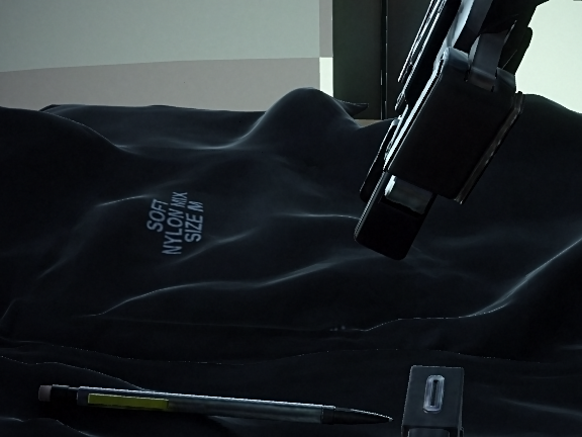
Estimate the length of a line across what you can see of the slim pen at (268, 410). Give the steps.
True size ≈ 14.8 cm
Edge pixels: (38, 392), (393, 420)
Size in the image = √((393 − 38)² + (420 − 392)²) = 356 px
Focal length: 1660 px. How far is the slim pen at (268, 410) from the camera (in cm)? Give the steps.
Distance = focal length × true size ÷ size in the image = 1660 × 14.8 ÷ 356 = 69.0 cm
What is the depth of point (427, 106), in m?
0.581
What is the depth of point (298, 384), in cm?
72.9
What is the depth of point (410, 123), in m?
0.592
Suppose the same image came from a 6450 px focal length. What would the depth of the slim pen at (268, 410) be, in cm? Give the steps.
Distance = focal length × true size ÷ size in the image = 6450 × 14.8 ÷ 356 = 268.1 cm
